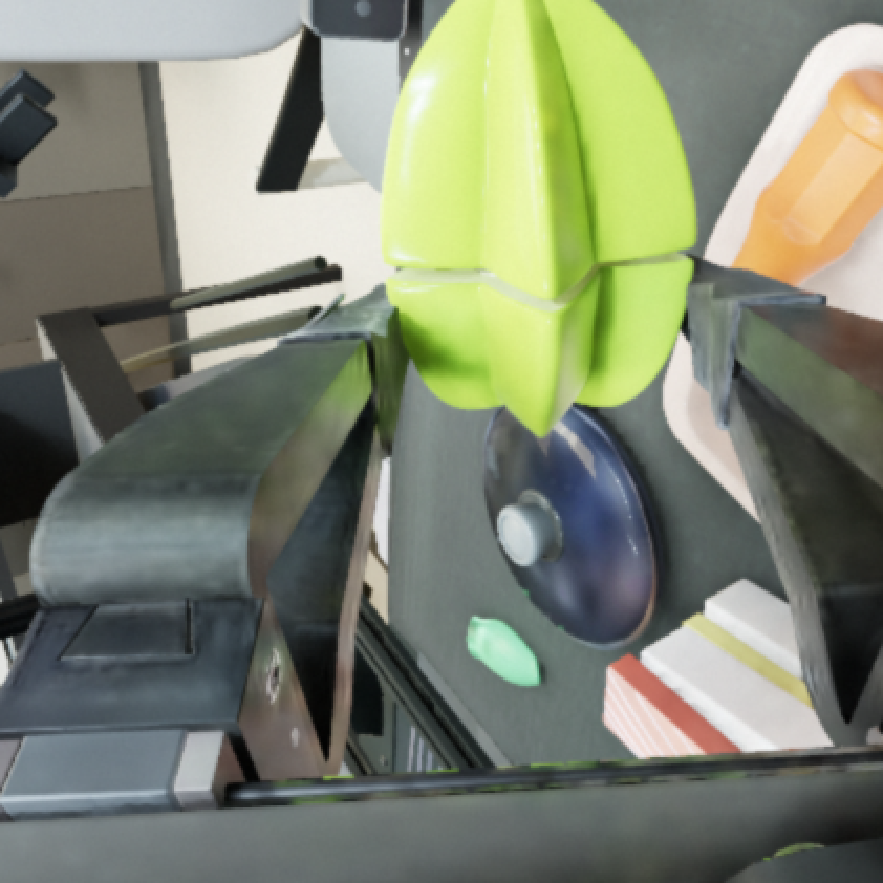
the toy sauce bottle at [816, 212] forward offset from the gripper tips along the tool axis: 6cm
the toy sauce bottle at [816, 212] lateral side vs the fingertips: right
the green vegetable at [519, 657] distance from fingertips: 33cm
